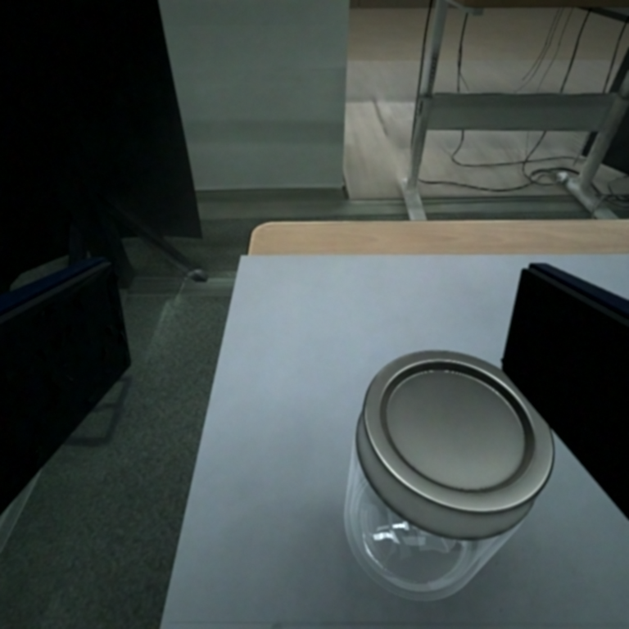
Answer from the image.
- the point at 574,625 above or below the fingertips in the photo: Below
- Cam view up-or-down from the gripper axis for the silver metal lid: Down
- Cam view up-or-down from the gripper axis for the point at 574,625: Down
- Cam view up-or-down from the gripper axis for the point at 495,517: Down
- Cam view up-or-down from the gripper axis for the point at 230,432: Down
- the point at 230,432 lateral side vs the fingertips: Left
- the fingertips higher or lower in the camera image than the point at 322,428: Higher
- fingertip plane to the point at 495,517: 0.013 m
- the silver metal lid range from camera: 0.147 m
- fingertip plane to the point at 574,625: 0.041 m
